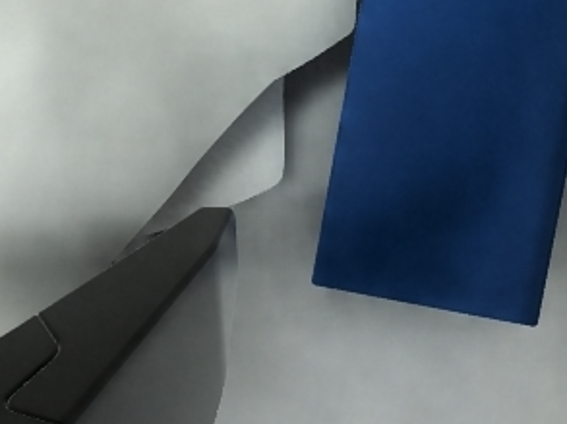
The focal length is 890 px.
Which of the blue block seen at [438, 196] or point [149, 258] is the shorter distance from the camera?
Point [149, 258]
Distance of point [200, 14] from the lens?
4.7 in
Which would the camera see as farther away: point [339, 84] or point [355, 134]?
Point [339, 84]
What is the depth value of point [80, 182]?
5.0 in
Estimate the distance between the camera and point [149, 95].
4.8 in
Camera distance of point [31, 95]?
4.7 in
Tell me the distance between the blue block seen at [438, 196] and point [31, 95].
2.2 in
